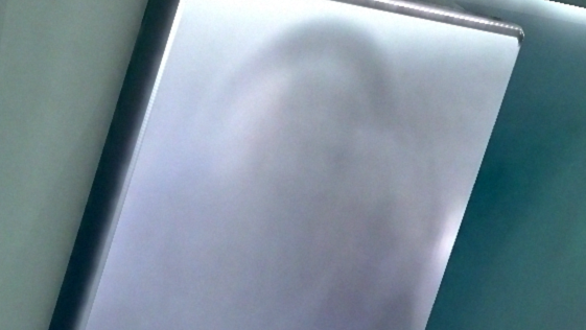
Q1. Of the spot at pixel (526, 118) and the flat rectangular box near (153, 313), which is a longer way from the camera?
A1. The spot at pixel (526, 118) is the farther one.

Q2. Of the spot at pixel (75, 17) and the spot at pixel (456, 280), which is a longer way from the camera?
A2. The spot at pixel (456, 280) is the farther one.

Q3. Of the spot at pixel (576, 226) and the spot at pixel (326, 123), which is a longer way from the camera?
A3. The spot at pixel (576, 226) is the farther one.

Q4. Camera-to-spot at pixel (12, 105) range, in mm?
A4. Approximately 697 mm.

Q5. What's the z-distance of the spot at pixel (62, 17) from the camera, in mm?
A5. Estimated at 685 mm.

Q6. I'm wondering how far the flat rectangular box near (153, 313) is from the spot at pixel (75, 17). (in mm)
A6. 117 mm or so.

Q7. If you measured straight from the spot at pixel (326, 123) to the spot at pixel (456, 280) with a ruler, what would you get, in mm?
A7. That's roughly 452 mm.

